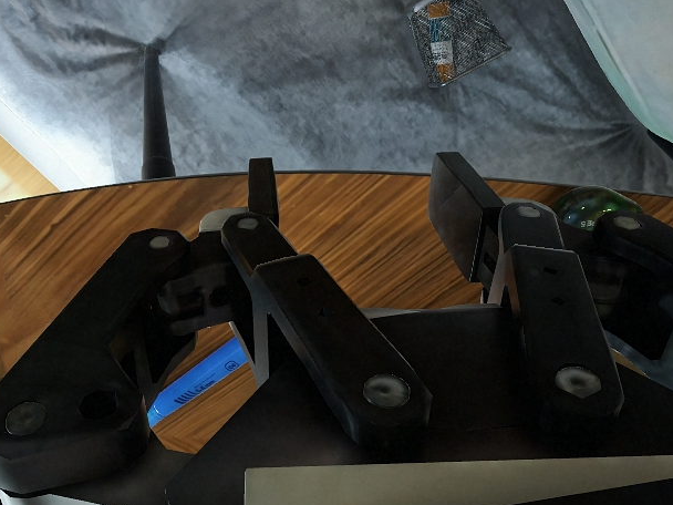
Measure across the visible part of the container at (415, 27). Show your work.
True size ≈ 9.6 cm
Opposite edges: (418, 50), (486, 13)
Size in the image = √((486 − 418)² + (50 − 13)²) = 77 px
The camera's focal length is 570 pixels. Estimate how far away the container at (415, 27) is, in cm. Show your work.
Depth = focal length × true size ÷ size in the image = 570 × 9.6 ÷ 77 = 71.1 cm
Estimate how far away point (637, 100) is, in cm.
67.5
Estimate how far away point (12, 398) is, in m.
0.080
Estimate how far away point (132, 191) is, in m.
0.331
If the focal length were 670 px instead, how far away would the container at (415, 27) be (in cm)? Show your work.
Depth = focal length × true size ÷ size in the image = 670 × 9.6 ÷ 77 = 83.5 cm
